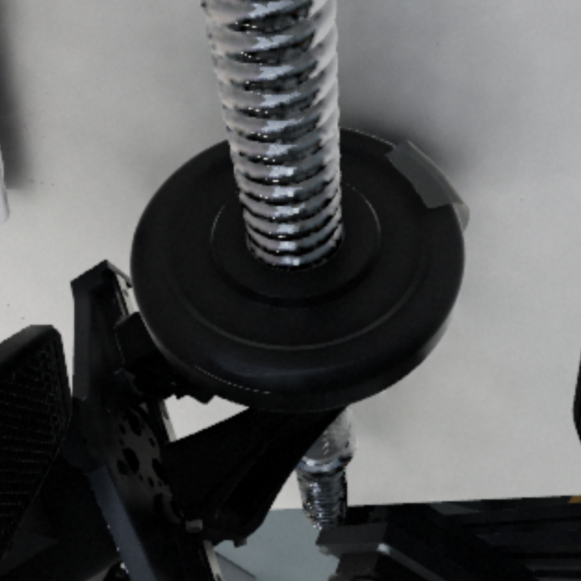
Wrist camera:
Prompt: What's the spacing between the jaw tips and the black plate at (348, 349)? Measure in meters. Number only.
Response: 0.032

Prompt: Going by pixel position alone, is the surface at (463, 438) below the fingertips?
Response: yes

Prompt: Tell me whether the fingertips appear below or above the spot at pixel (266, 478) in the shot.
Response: above

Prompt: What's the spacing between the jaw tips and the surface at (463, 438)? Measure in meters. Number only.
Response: 0.253

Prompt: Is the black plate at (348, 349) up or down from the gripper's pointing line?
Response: down

